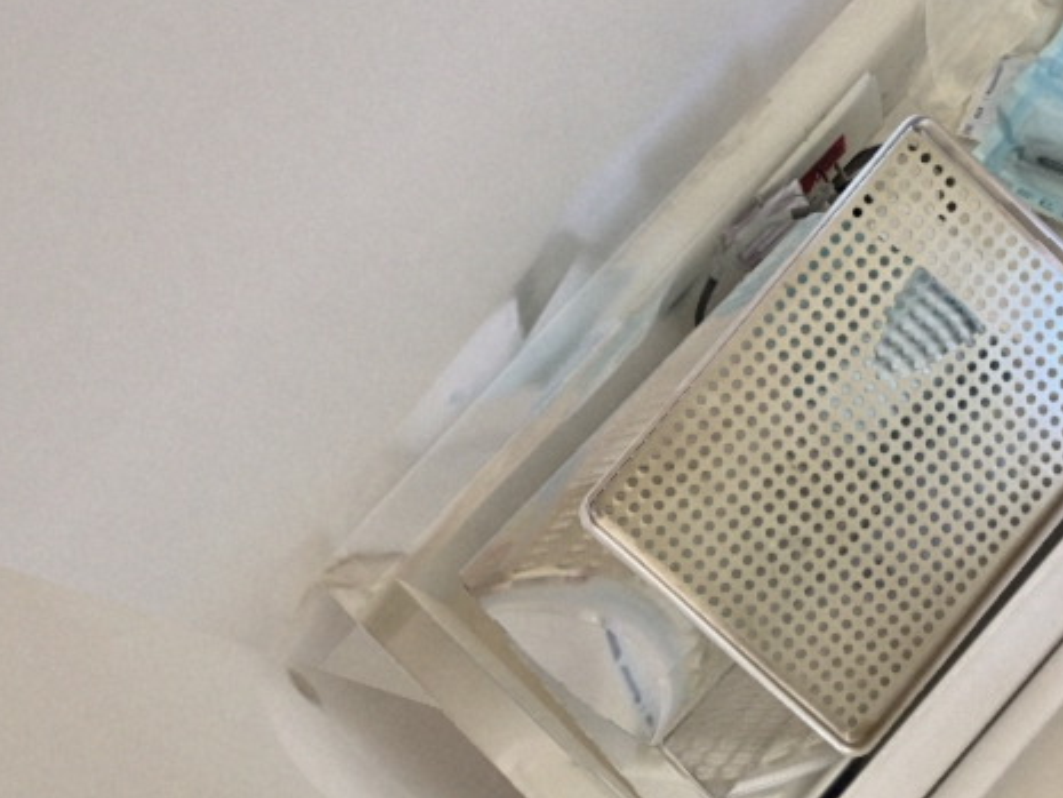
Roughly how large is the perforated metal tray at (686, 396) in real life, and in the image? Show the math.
Actual span ≈ 30.6 cm
Edge pixels: (712, 642), (1056, 235)
Apparent span = √((1056 − 712)² + (642 − 235)²) = 533 px
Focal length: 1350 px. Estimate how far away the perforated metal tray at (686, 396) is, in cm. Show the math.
Distance = focal length × actual span ÷ apparent span = 1350 × 30.6 ÷ 533 = 77.5 cm
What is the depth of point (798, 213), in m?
0.831
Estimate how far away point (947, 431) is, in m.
0.776
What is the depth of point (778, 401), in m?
0.757
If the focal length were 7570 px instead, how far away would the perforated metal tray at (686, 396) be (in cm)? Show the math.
Distance = focal length × actual span ÷ apparent span = 7570 × 30.6 ÷ 533 = 434.6 cm
